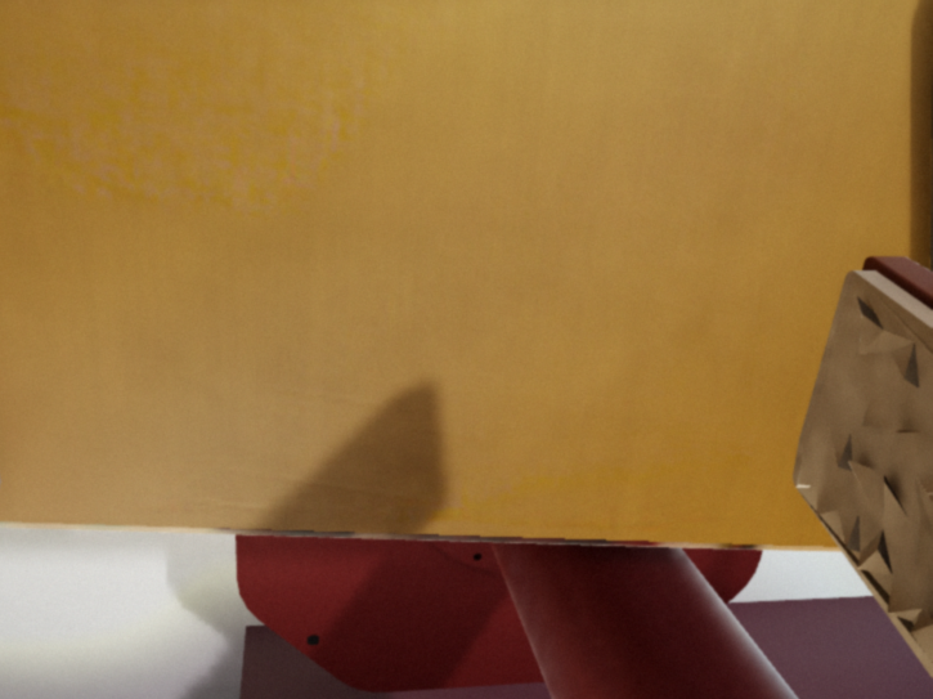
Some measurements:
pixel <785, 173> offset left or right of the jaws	right: 0.06 m
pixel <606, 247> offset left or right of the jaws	right: 0.03 m
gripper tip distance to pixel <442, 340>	0.05 m
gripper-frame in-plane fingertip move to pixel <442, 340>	right: 0.01 m, down: 0.02 m
